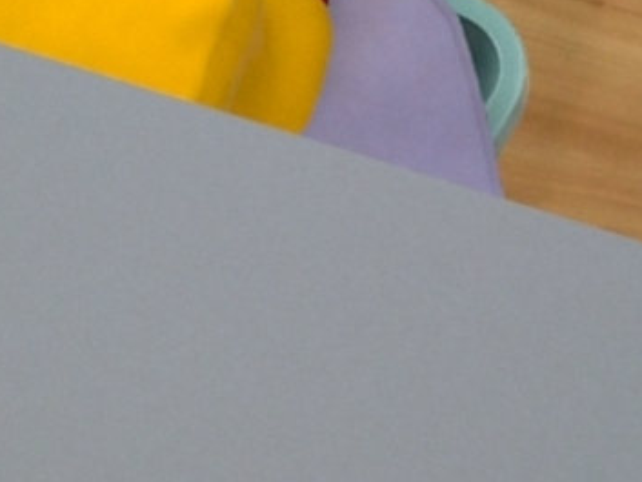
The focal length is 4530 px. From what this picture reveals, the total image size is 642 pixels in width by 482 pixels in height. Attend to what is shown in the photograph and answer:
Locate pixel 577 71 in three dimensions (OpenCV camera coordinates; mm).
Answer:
(107, -70, 1886)

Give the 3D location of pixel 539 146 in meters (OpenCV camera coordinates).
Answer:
(0.090, -0.039, 1.873)

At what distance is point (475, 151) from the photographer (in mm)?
1679

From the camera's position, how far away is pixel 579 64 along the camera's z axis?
1.887 m

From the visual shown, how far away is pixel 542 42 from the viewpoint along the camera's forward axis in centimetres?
189.2

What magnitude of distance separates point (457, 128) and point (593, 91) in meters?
0.214

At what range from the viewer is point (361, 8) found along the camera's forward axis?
1701mm

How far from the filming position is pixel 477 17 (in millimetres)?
1735

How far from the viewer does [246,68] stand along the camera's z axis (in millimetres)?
1639

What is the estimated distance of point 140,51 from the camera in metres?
1.571

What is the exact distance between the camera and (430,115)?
1.677m

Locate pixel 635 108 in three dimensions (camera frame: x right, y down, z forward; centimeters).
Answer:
(13.0, -5.5, 187.9)

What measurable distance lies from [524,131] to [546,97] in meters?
0.018

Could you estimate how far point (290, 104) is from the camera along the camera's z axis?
5.471 feet
